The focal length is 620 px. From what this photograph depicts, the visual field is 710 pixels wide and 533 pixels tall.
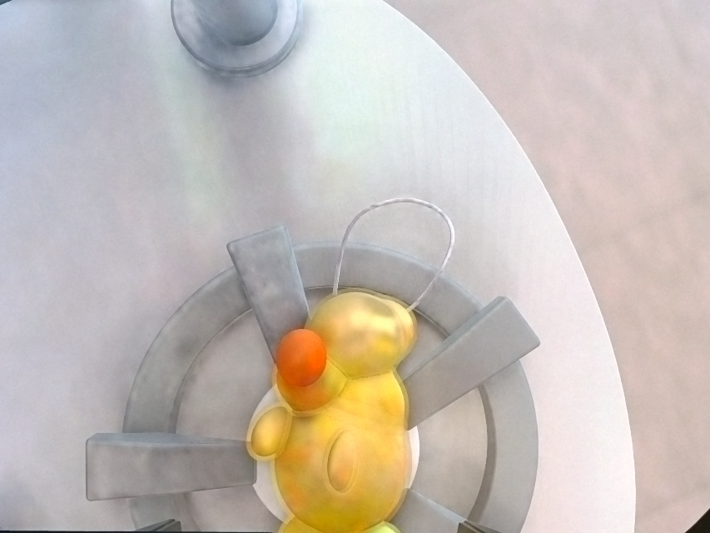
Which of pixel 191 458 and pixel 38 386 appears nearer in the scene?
pixel 191 458

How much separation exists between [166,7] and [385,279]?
0.113 metres

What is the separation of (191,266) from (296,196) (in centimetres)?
4.1

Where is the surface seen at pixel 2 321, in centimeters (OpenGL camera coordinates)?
(-11.3, -1.7, -20.0)

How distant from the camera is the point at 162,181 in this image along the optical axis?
202mm

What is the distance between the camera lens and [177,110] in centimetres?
20.2

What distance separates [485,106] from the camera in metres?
0.205

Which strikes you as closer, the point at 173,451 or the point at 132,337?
the point at 173,451

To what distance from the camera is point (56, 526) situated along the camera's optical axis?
0.658 ft

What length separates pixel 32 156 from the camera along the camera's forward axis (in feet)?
0.658

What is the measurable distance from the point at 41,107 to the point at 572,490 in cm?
21.5

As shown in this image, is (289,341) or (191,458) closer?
(289,341)

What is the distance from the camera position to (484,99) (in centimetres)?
20.5

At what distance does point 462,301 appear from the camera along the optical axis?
19.5 centimetres

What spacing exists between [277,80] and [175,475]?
126 millimetres

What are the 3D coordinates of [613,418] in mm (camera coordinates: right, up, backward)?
(87, -51, -206)

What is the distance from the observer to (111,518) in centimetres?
20.1
